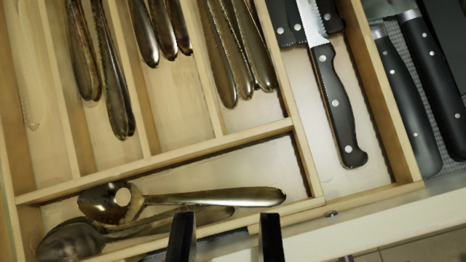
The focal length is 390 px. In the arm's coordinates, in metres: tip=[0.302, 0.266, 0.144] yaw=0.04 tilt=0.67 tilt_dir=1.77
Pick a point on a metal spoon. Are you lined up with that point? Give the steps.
Metal spoon: pixel (68, 238)
Spot straight below the gripper: (257, 204)
Gap right in the picture ≈ -0.161 m
Gap up in the picture ≈ -0.030 m
Picture right, in the arm's axes = (cos(yaw), sin(yaw)) = (cos(0.04), sin(0.04)) = (0.999, 0.040)
Picture up, in the arm's axes = (-sin(yaw), cos(yaw)) = (-0.040, 0.999)
Move = gap right * picture right + gap up * picture up = -0.161 * (0.999, 0.040) + (-0.030) * (-0.040, 0.999) = (-0.160, -0.036) m
Goal = tip + move = (0.302, 0.266) + (-0.160, -0.036) = (0.142, 0.230) m
Length of the move = sqrt((-0.160)^2 + (-0.036)^2) = 0.164 m
Lined up (within 0.02 m)? 0.164 >= 0.02, so no
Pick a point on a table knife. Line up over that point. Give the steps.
Table knife: pixel (242, 73)
Spot straight below the gripper: (257, 204)
Gap right in the picture ≈ -0.012 m
Gap up in the picture ≈ 0.110 m
Picture right, in the arm's axes = (cos(yaw), sin(yaw)) = (cos(0.04), sin(0.04)) = (0.999, 0.040)
Picture up, in the arm's axes = (-sin(yaw), cos(yaw)) = (-0.040, 0.999)
Move = gap right * picture right + gap up * picture up = -0.012 * (0.999, 0.040) + 0.110 * (-0.040, 0.999) = (-0.016, 0.109) m
Goal = tip + move = (0.302, 0.266) + (-0.016, 0.109) = (0.286, 0.375) m
Length of the move = sqrt((-0.016)^2 + 0.109^2) = 0.110 m
Already lined up (within 0.02 m)? 0.110 >= 0.02, so no
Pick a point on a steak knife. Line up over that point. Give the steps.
Steak knife: pixel (354, 159)
Spot straight below the gripper: (257, 204)
Gap right in the picture ≈ 0.078 m
Gap up in the picture ≈ 0.036 m
Picture right, in the arm's axes = (cos(yaw), sin(yaw)) = (cos(0.04), sin(0.04)) = (0.999, 0.040)
Picture up, in the arm's axes = (-sin(yaw), cos(yaw)) = (-0.040, 0.999)
Move = gap right * picture right + gap up * picture up = 0.078 * (0.999, 0.040) + 0.036 * (-0.040, 0.999) = (0.076, 0.039) m
Goal = tip + move = (0.302, 0.266) + (0.076, 0.039) = (0.378, 0.305) m
Length of the move = sqrt(0.076^2 + 0.039^2) = 0.085 m
Already lined up (within 0.02 m)? 0.085 >= 0.02, so no
